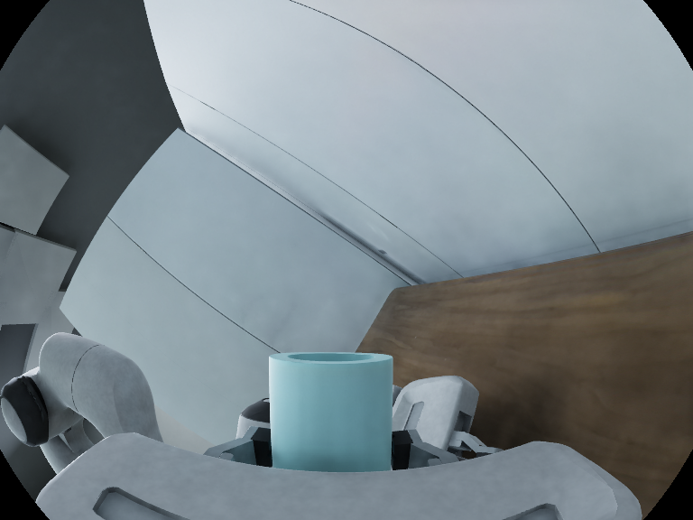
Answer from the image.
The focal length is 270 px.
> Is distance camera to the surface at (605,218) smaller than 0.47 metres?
Yes.
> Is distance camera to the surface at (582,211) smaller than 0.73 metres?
Yes.
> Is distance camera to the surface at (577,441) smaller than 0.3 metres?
Yes.
